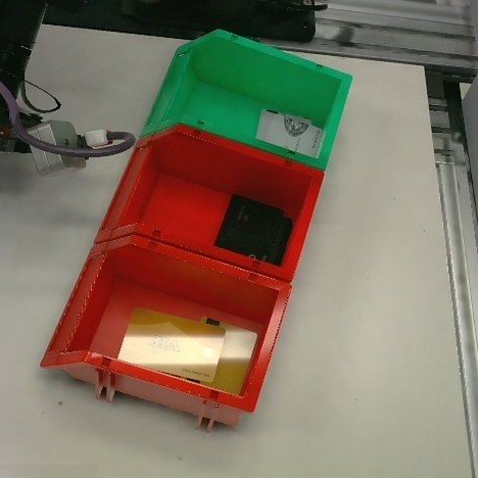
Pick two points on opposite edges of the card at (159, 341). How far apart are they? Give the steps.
Actual size ≈ 8.6 cm
Opposite edges: (125, 333), (219, 356)
Apparent size = √((219 - 125)² + (356 - 333)²) = 97 px
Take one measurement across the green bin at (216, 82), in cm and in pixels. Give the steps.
Actual size ≈ 18.6 cm
Opposite edges: (163, 79), (336, 130)
Apparent size = √((336 - 163)² + (130 - 79)²) = 180 px
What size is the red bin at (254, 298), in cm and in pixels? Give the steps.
Actual size ≈ 18.5 cm
Opposite edges: (67, 301), (268, 365)
Apparent size = √((268 - 67)² + (365 - 301)²) = 211 px
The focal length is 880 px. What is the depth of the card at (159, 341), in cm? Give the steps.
Depth = focal length × actual size / apparent size = 880 × 8.6 / 97 = 78.0 cm
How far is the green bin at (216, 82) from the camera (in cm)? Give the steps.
Depth = focal length × actual size / apparent size = 880 × 18.6 / 180 = 90.9 cm
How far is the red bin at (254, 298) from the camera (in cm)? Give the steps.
Depth = focal length × actual size / apparent size = 880 × 18.5 / 211 = 77.2 cm
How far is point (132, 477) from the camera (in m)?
0.732
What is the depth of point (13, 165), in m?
0.836
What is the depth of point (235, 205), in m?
0.860
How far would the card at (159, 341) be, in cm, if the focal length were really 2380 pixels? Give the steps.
Depth = focal length × actual size / apparent size = 2380 × 8.6 / 97 = 211.0 cm
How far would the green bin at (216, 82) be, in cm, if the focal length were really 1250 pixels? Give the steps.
Depth = focal length × actual size / apparent size = 1250 × 18.6 / 180 = 129.2 cm
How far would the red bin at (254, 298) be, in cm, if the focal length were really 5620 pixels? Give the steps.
Depth = focal length × actual size / apparent size = 5620 × 18.5 / 211 = 492.7 cm
